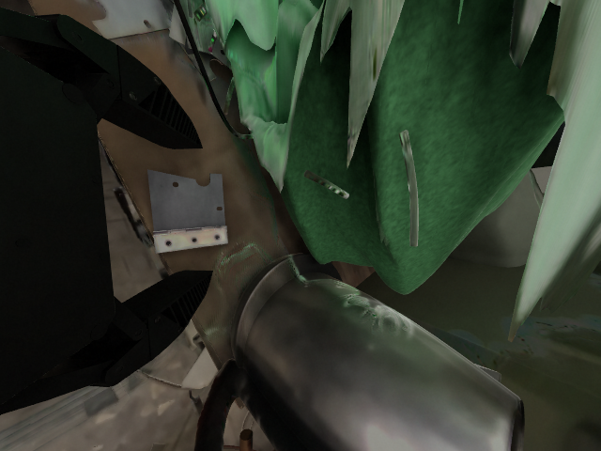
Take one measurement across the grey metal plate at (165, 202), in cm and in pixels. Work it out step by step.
Actual size ≈ 4.4 cm
Opposite edges: (185, 177), (188, 228)
Size in pixels = sqrt((188 - 185)^2 + (228 - 177)^2) = 51 px
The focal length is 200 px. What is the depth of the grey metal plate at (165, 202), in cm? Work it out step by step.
Depth = focal length * actual size / size in pixels = 200 * 4.4 / 51 = 17.3 cm
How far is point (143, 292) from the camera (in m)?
0.120
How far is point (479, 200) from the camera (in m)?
0.126
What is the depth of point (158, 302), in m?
0.109
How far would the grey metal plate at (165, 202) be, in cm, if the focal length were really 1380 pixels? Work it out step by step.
Depth = focal length * actual size / size in pixels = 1380 * 4.4 / 51 = 119.1 cm
